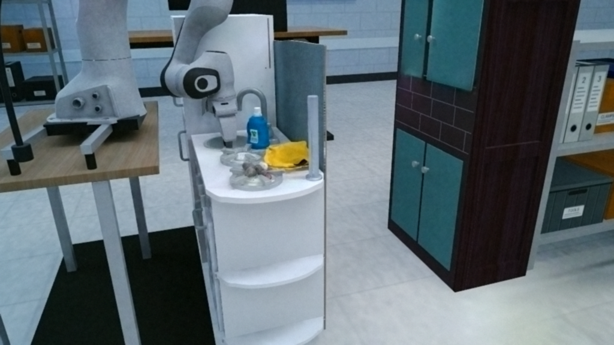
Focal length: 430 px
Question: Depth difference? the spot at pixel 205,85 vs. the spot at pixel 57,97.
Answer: by 20.1 cm

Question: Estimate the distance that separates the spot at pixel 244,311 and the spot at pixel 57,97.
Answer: I'd say 70.2 cm.

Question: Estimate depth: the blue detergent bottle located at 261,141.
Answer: Depth: 125.8 cm.

